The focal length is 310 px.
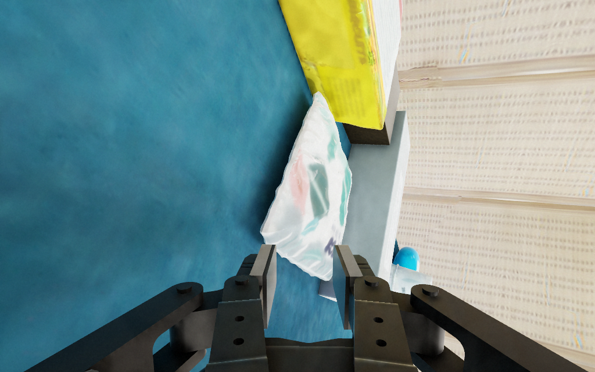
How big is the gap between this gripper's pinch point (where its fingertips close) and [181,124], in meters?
0.09

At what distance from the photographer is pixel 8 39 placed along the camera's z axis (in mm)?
93

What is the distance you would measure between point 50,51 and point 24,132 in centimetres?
2.8

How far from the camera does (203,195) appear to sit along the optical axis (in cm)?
17.3

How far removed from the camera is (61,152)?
10.8 centimetres

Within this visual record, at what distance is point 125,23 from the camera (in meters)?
0.12

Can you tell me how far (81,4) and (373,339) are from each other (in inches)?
5.57

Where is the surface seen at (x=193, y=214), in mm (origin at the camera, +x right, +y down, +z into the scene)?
(-56, 15, 167)

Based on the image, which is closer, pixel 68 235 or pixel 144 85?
pixel 68 235

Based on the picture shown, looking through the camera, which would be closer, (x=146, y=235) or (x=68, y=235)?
(x=68, y=235)

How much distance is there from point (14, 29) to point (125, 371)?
4.09 inches

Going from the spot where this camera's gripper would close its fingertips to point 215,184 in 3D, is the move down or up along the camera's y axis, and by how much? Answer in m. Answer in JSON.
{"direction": "up", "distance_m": 0.040}

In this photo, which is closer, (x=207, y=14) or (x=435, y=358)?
(x=435, y=358)

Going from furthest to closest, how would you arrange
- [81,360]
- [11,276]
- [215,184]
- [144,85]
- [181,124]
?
[215,184] → [181,124] → [144,85] → [11,276] → [81,360]

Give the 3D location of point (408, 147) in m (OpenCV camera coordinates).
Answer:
(0.160, -0.056, 0.448)

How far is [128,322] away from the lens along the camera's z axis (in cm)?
8.7

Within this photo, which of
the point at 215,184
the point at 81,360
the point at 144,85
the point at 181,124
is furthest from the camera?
the point at 215,184

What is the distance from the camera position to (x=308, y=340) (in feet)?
1.12

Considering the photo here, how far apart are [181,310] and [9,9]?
10.4 cm

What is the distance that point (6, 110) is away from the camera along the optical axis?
0.09m

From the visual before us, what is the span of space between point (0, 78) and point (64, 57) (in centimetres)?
2.0

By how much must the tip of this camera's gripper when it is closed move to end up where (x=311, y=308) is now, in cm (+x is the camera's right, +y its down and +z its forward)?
(1.2, 9.3, 18.9)

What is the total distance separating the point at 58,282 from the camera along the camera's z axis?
0.11 m

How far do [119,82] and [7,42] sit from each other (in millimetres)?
35

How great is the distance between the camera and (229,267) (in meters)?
0.20

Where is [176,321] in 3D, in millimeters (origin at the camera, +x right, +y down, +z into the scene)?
(-36, 41, 94)

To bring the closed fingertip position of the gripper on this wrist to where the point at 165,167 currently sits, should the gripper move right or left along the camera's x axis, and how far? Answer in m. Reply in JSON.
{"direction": "left", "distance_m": 0.066}
